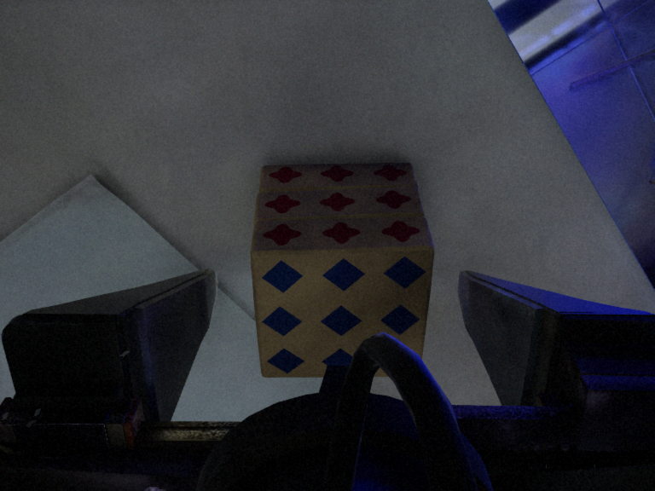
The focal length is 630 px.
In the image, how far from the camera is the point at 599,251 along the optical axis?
266 millimetres

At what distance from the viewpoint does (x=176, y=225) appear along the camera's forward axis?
0.257 m

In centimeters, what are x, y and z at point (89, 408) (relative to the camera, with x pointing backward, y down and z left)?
(-14.9, 3.8, 5.6)

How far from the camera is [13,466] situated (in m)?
0.139

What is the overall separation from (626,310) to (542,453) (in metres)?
0.041

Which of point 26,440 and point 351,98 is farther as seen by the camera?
point 351,98

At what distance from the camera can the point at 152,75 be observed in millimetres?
220

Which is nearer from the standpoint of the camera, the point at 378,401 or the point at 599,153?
the point at 378,401

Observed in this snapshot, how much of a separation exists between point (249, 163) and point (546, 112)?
0.111 meters

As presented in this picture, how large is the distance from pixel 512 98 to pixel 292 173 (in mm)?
84

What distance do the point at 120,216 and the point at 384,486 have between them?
0.581ft

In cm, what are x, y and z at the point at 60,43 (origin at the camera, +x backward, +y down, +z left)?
(-21.4, -6.9, 9.0)

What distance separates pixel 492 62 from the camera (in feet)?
0.716

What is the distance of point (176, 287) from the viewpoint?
18.6 cm

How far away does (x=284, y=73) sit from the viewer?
220 millimetres

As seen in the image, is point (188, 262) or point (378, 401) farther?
point (188, 262)

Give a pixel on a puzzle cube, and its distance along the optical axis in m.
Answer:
(316, 288), 0.202 m

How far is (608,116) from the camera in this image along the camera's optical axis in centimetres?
103.2
